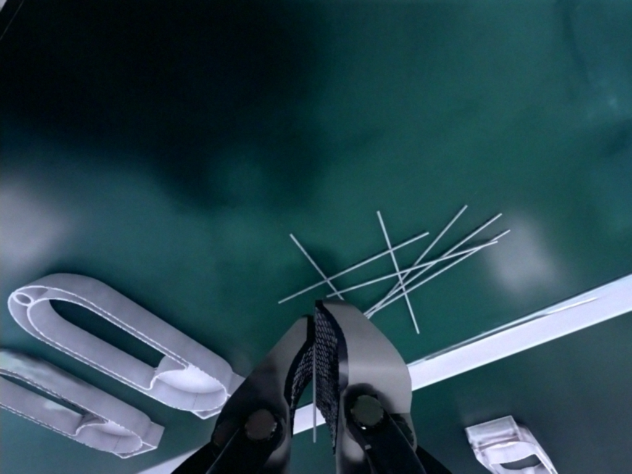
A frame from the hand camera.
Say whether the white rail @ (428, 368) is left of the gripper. Nope.
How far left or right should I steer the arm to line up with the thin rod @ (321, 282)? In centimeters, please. 0.4 cm to the right.
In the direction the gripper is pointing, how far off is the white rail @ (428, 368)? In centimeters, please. 5.6 cm.
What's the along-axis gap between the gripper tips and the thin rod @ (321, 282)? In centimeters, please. 5.4 cm.
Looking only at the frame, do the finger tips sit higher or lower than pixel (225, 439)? Higher.
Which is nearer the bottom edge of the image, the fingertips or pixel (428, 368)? Pixel (428, 368).
